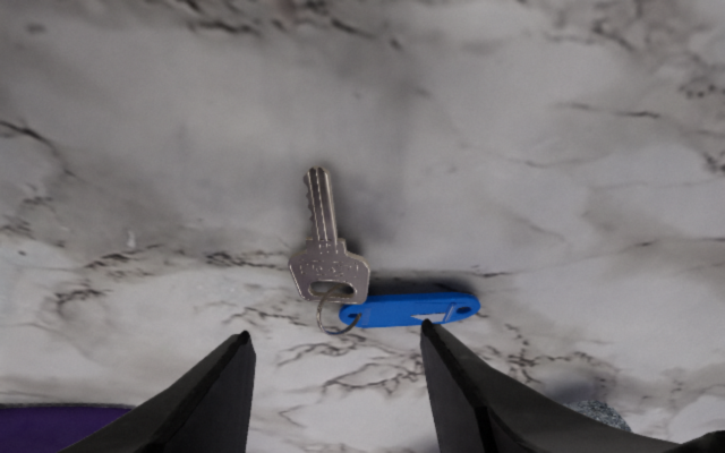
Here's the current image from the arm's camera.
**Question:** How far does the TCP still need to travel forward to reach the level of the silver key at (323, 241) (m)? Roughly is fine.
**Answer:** about 0.03 meters

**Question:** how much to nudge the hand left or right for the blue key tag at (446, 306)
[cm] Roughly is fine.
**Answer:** 4 centimeters to the right

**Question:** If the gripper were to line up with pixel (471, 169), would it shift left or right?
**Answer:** right

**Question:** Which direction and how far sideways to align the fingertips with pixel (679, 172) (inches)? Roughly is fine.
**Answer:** 4 inches to the right

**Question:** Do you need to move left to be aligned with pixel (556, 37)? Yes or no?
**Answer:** no

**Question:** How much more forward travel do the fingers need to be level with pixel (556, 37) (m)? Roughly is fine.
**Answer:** about 0.04 meters

